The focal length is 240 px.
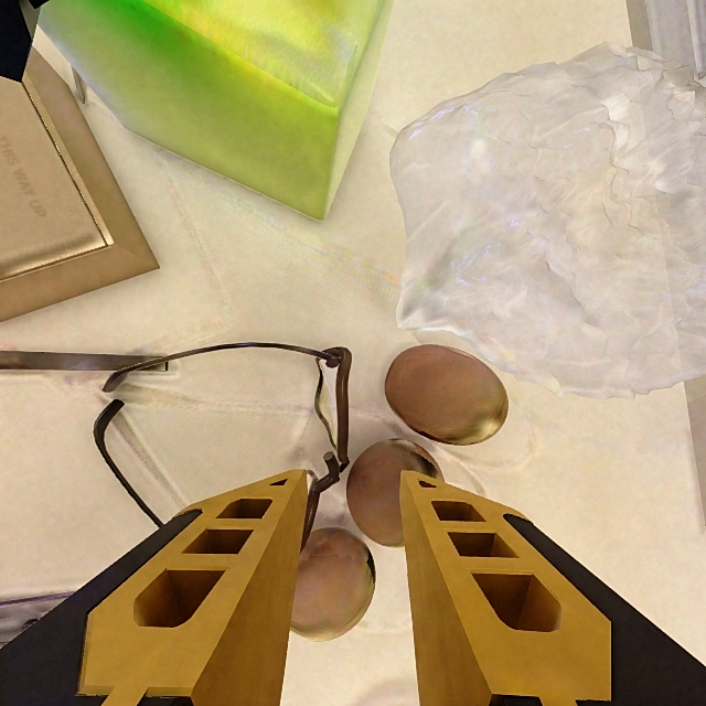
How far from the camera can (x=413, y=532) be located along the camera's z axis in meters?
0.065

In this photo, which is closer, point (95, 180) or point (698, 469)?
point (95, 180)

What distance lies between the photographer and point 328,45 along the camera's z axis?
79 mm

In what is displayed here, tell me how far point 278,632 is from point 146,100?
0.202 meters

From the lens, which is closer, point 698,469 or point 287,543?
point 287,543

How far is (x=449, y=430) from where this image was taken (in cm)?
13.7

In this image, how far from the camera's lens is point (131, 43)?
8.5cm

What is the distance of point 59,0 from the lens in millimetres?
79

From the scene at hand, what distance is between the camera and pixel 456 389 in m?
0.133

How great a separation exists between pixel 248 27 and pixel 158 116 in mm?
74

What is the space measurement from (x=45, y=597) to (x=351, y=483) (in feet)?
0.603

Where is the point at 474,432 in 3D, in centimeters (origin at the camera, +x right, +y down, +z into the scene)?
(7.1, 4.7, 13.9)

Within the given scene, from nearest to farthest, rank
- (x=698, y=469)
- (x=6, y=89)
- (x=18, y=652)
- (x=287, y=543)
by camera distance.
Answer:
1. (x=18, y=652)
2. (x=287, y=543)
3. (x=6, y=89)
4. (x=698, y=469)

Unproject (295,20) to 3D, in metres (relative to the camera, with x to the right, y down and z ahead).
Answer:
(-0.019, -0.107, 0.077)

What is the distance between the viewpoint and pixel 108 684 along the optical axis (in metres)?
0.026

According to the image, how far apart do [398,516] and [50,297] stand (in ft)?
0.713

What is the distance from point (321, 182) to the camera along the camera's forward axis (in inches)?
4.74
